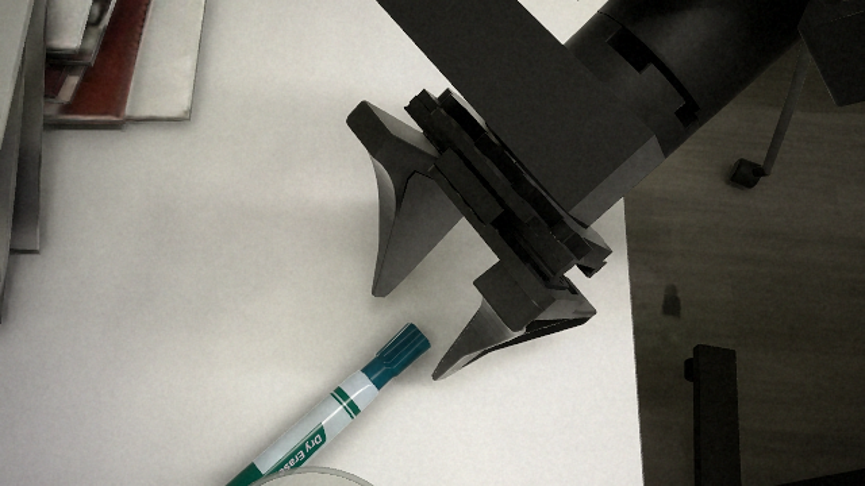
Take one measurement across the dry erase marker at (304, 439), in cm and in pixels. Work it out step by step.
Actual size ≈ 1.7 cm
Edge pixels: (292, 426), (316, 453)
Size in the image = sqrt((316 - 292)^2 + (453 - 426)^2) = 36 px
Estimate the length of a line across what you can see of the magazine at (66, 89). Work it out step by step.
Actual size ≈ 2.6 cm
Edge pixels: (54, 102), (85, 71)
Size in the image = sqrt((85 - 54)^2 + (102 - 71)^2) = 44 px
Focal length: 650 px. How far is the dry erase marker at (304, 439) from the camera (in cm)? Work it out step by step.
Distance from the camera = focal length * actual size / size in the image = 650 * 1.7 / 36 = 30.7 cm
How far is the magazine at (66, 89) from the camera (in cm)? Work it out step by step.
Distance from the camera = focal length * actual size / size in the image = 650 * 2.6 / 44 = 38.4 cm
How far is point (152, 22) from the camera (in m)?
0.416
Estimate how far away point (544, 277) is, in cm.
20.6
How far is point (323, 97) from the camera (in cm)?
40.7
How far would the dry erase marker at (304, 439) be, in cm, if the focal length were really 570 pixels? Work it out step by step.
Distance from the camera = focal length * actual size / size in the image = 570 * 1.7 / 36 = 26.9 cm
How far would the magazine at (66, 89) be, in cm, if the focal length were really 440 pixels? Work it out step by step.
Distance from the camera = focal length * actual size / size in the image = 440 * 2.6 / 44 = 26.0 cm
